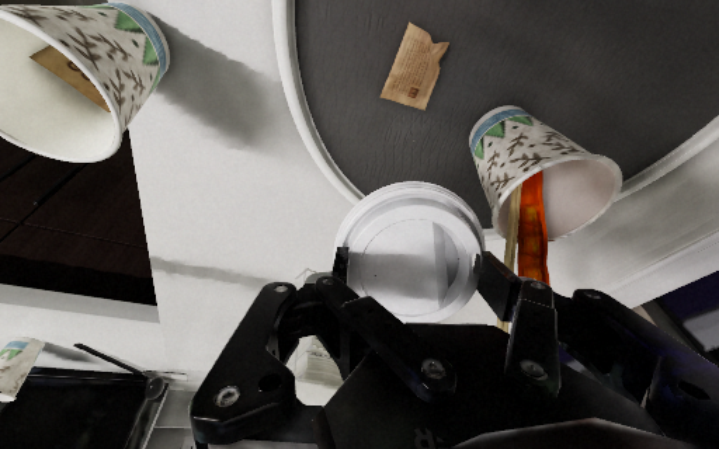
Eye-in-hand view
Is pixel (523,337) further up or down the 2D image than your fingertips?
Pixel (523,337) is further down in the 2D image.
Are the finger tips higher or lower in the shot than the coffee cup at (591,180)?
The finger tips are lower in the shot.
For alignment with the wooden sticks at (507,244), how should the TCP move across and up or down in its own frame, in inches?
To line the gripper up with the wooden sticks at (507,244) in its own frame, it should move 3.6 inches to the right and 0.6 inches down.
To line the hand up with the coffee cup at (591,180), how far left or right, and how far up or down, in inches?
Jog 6.1 inches to the right and 1.4 inches up.
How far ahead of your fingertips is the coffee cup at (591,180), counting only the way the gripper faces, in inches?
2.6 inches in the pointing direction.
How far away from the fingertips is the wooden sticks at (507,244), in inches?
It measures 4.3 inches.
